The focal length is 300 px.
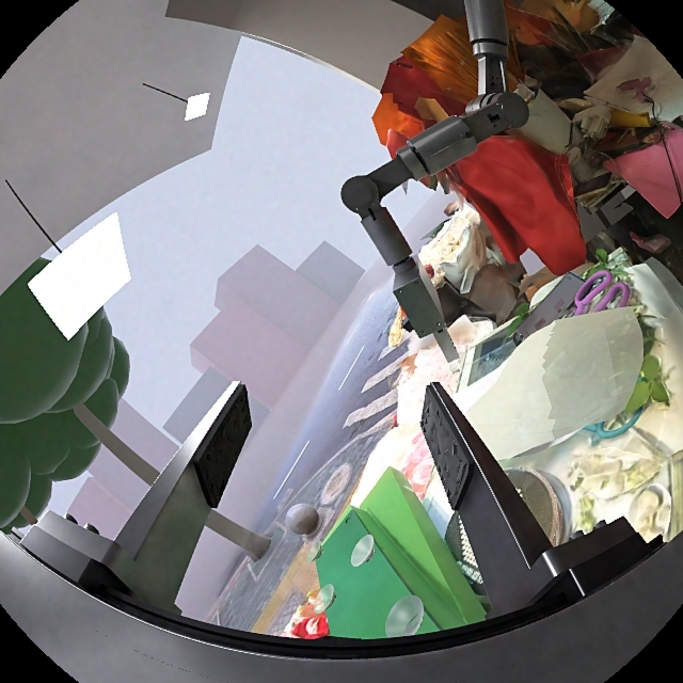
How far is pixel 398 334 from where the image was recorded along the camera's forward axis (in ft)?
4.52

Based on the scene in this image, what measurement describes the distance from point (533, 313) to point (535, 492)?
1.097 feet

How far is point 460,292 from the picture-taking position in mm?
1101

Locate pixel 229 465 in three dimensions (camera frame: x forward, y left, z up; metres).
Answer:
(0.097, 0.041, -0.046)

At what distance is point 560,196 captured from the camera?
56.2 centimetres

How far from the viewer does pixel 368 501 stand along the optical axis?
48.8cm

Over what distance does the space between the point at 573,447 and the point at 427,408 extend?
0.899ft

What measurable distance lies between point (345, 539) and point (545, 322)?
0.46 m

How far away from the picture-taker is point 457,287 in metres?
1.08

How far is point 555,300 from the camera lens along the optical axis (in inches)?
16.05

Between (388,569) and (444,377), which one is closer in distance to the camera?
(388,569)

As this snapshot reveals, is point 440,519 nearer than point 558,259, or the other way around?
point 440,519

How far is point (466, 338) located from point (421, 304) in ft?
2.20

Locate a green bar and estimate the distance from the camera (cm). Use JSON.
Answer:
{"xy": [400, 505], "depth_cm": 38.7}

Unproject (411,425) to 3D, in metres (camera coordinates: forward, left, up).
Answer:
(0.855, -0.211, -0.253)

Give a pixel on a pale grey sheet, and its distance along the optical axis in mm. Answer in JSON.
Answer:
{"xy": [545, 370], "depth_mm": 274}

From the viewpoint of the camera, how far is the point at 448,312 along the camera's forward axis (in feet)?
3.44

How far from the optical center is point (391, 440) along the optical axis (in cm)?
84.3

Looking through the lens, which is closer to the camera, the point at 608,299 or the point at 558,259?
the point at 608,299
